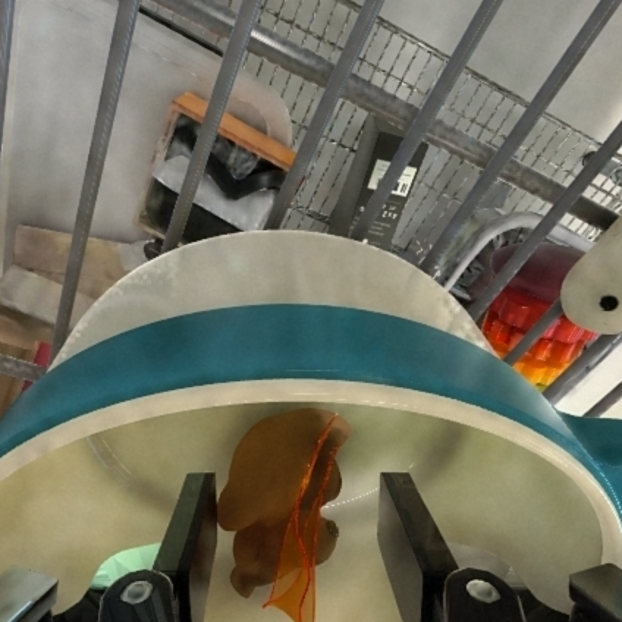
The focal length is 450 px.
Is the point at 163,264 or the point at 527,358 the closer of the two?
the point at 163,264

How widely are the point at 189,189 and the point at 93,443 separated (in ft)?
0.28

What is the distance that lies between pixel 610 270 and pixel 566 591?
2.70 inches

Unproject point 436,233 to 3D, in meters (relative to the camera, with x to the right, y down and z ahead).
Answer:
(0.237, -0.146, 0.903)

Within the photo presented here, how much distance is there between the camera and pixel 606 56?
29.97 inches

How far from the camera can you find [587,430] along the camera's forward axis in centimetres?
7.8

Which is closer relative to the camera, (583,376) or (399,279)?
(399,279)

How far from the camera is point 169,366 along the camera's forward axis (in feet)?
0.18

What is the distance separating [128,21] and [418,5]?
2.473 ft

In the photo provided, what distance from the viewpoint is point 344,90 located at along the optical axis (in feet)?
0.31

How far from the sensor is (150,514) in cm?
14.5

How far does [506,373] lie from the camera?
7.0cm

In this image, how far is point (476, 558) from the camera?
9.2cm

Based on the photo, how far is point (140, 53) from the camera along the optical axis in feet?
1.44

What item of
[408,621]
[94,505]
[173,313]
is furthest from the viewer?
[94,505]

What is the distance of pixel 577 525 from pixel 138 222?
469 mm

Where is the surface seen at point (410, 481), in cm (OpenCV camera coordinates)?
(2.4, 4.3, 11.4)

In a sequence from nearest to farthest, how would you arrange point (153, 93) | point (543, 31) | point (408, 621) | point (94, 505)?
point (408, 621)
point (94, 505)
point (153, 93)
point (543, 31)

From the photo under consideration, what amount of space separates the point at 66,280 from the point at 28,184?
487 millimetres

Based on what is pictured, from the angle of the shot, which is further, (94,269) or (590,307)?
(94,269)

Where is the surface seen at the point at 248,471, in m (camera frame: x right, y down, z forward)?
(-0.018, 0.044, 0.122)

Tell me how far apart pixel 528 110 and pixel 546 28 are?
0.80m

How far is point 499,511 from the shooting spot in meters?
0.12
